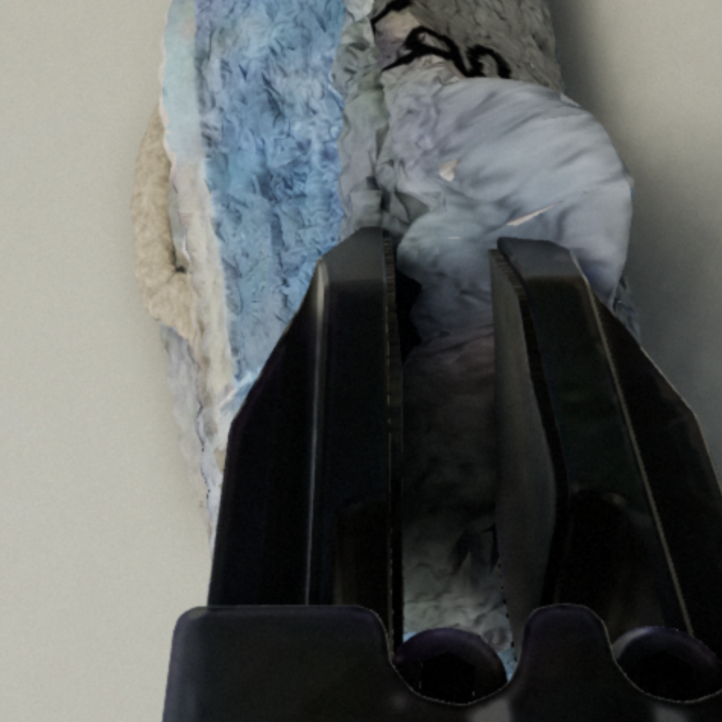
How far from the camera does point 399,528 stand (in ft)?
0.257

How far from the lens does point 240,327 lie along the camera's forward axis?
0.659 feet

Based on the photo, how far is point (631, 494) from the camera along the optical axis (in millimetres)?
75

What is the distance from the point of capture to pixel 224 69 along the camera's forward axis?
212mm

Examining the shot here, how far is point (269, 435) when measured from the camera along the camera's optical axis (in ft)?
0.289

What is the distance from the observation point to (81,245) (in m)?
0.266

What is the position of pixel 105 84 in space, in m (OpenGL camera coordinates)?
(-0.069, 0.075, -0.274)

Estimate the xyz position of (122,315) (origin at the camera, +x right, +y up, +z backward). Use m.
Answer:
(-0.060, 0.011, -0.254)

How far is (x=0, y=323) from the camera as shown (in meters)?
0.276

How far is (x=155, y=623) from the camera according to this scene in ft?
0.752

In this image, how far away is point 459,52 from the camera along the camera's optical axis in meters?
0.141

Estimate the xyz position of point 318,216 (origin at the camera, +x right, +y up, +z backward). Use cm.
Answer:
(-0.8, 2.8, -19.6)

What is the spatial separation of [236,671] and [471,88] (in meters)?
0.091
